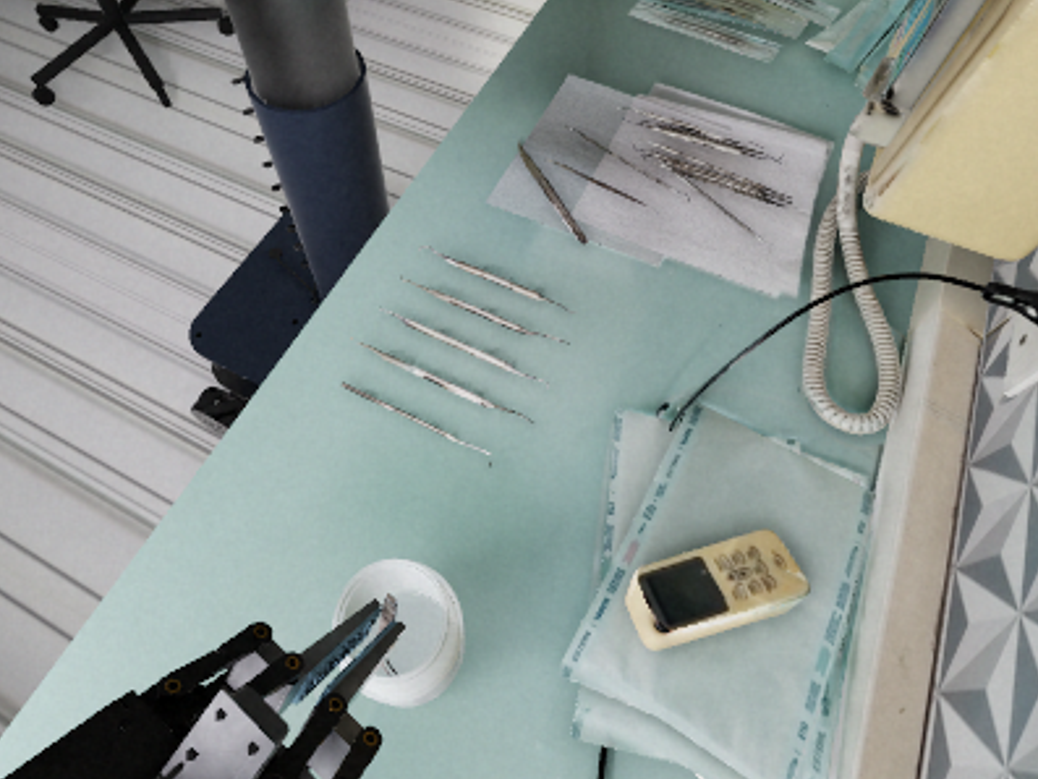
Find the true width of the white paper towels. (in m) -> 0.305 m
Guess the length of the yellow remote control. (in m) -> 0.122 m
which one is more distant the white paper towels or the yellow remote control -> The white paper towels
